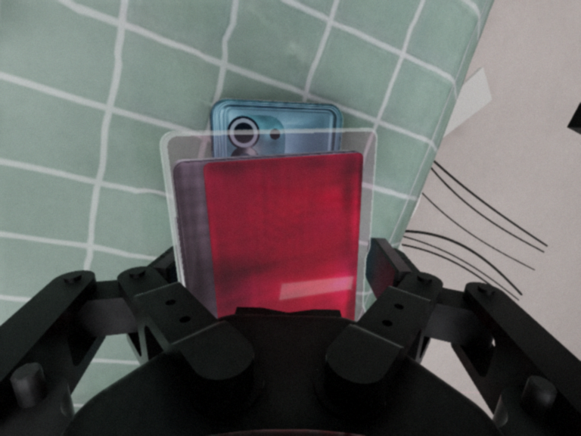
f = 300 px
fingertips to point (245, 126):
6.9 centimetres
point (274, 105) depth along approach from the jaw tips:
3.0 centimetres
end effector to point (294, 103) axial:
3.3 centimetres
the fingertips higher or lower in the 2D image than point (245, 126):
lower
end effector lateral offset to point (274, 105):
left 0.7 centimetres
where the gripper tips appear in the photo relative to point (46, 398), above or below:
above
